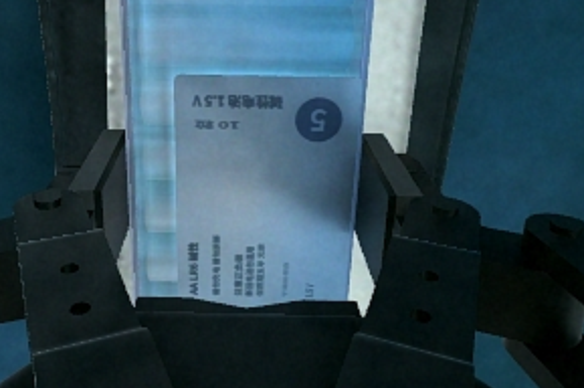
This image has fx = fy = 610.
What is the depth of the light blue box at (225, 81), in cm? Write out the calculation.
True size ≈ 5.3 cm
Edges: (123, 81), (367, 81)
Size in pixels = 367 - 123 = 244 px
Distance from the camera = focal length * true size / size in pixels = 610 * 5.3 / 244 = 13.2 cm
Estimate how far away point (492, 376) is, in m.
0.256
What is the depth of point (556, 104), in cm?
21.8
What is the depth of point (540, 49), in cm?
21.2
